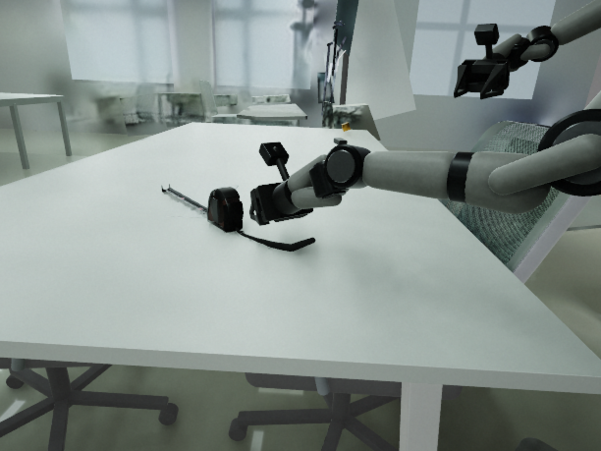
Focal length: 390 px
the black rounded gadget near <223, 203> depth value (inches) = 30.5
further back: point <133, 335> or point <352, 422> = point <352, 422>
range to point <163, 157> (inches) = 58.2
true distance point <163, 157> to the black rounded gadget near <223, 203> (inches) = 32.5
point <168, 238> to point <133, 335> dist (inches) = 12.2
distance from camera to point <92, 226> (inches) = 31.3
